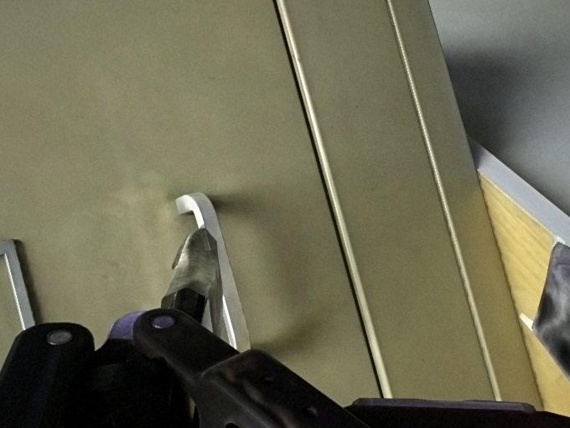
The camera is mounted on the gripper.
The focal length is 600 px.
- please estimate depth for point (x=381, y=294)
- 37.9 cm.
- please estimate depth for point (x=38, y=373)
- 9.7 cm.
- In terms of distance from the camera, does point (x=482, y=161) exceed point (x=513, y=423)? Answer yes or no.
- Yes.
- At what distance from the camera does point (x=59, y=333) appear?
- 10.7 cm.
